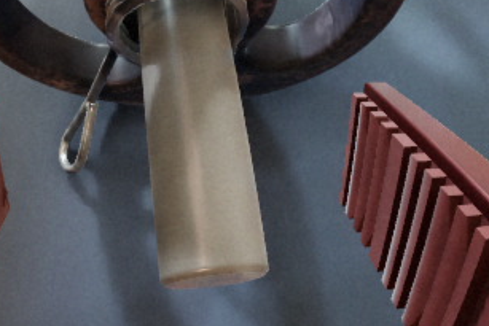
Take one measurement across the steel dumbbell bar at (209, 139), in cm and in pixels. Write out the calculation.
True size ≈ 2.5 cm
Edges: (148, 146), (246, 136)
Size in the image = √((246 - 148)² + (146 - 136)²) = 99 px
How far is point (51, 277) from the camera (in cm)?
19.1
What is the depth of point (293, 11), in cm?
24.2
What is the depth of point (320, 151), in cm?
21.2
